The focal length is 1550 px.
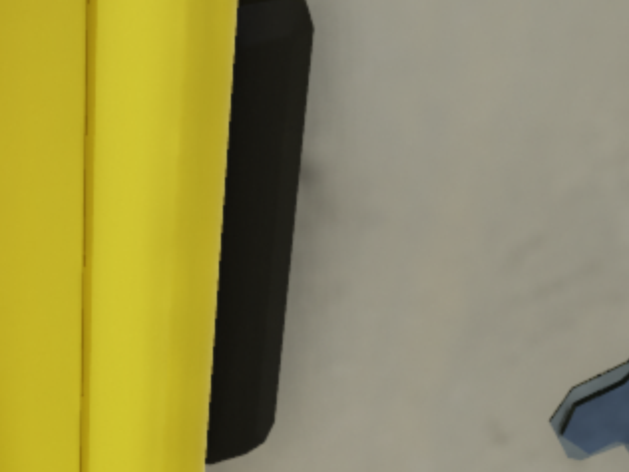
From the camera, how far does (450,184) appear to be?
0.338ft

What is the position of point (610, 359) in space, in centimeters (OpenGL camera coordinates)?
(2.0, -0.9, -11.1)

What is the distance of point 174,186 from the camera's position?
7.8 centimetres

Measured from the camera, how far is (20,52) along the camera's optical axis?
0.070 m

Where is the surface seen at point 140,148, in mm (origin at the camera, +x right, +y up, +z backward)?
(-8, 4, -75)

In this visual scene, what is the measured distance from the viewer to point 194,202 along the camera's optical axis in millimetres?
80

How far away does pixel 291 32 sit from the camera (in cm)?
8.4

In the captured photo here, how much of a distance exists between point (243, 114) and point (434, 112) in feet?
0.063

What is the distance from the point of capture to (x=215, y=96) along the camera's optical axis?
0.256 feet

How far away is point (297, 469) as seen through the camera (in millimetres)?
111

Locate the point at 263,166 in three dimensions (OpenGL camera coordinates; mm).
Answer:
(-3, 4, -87)

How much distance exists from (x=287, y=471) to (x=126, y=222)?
0.039 m

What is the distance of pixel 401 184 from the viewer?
4.04 inches

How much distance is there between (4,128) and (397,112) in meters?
0.035

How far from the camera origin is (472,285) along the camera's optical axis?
10.7cm

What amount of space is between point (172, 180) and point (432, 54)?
0.027 m
